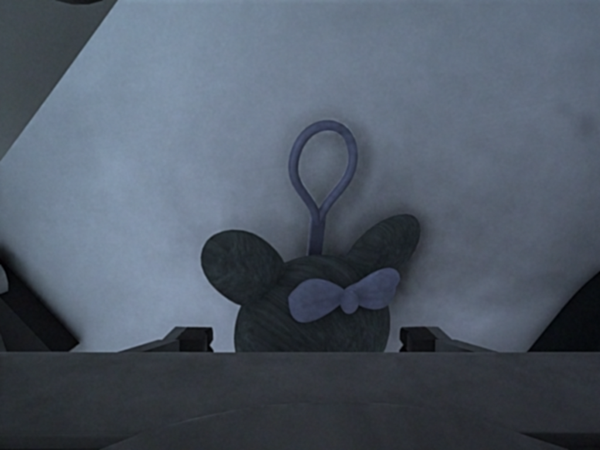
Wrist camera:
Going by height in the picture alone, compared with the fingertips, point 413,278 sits higher.
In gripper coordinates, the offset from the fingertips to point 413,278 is 48 millimeters right, 24 millimeters up and 14 millimeters forward.
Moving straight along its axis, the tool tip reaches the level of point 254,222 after 24 millimeters.
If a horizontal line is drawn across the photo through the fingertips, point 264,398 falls below it.
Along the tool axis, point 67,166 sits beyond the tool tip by 39 millimeters.
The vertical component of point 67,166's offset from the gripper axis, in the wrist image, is 76 millimeters up.
